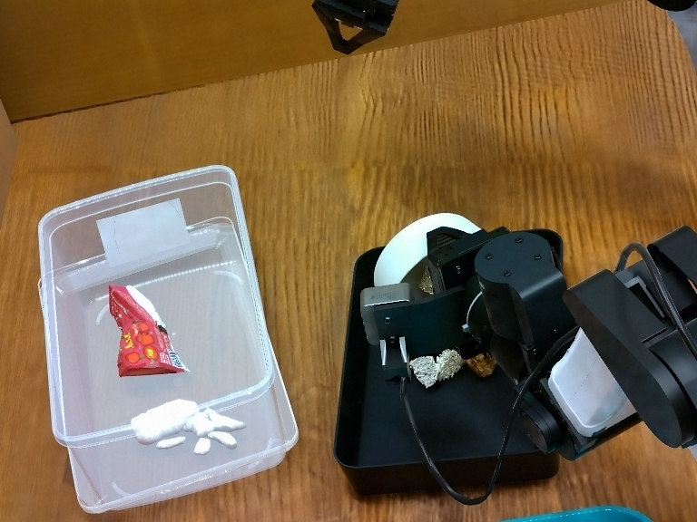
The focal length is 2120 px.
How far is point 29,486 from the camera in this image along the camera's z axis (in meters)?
1.827

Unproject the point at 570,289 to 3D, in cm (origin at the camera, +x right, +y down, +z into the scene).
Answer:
(13.9, 1.8, 133.1)

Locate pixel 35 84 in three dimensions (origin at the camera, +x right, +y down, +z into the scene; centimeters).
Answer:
(-32.7, -18.5, 221.7)

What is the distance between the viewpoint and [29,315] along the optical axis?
6.567 ft

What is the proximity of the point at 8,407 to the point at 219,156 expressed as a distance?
36.6 cm

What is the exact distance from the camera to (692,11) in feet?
5.006

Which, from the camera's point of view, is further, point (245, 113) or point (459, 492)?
point (245, 113)

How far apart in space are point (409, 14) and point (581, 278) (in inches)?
16.91

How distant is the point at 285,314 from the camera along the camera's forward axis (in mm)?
1922

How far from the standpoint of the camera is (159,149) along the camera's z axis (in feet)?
7.072

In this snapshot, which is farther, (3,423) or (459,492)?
(3,423)

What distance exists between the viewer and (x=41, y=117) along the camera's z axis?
7.373 ft

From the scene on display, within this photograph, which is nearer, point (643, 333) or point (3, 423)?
point (643, 333)

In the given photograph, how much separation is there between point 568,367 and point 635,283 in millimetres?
141

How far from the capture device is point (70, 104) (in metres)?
2.235

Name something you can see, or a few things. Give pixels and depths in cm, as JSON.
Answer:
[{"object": "red candy wrapper", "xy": [135, 341], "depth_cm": 187.5}, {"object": "clear plastic bin", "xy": [152, 233], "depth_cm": 196.0}]

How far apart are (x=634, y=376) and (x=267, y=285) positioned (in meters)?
0.706

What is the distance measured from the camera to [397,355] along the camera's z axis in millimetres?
1659
